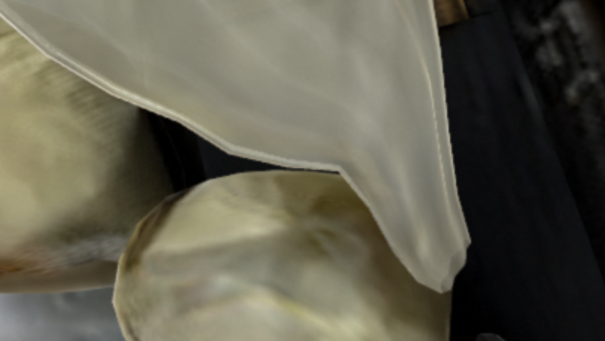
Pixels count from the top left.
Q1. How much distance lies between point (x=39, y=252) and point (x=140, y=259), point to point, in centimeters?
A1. Looks like 2.6 centimeters.

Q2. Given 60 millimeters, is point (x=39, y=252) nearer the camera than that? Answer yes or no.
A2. no

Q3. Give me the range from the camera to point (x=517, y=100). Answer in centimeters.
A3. It's roughly 14.7 centimeters from the lens.

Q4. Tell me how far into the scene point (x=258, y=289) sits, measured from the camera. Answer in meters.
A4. 0.093 meters.

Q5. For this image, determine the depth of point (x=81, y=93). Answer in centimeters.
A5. About 13.3 centimeters from the camera.

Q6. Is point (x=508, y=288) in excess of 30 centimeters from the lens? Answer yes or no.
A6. no

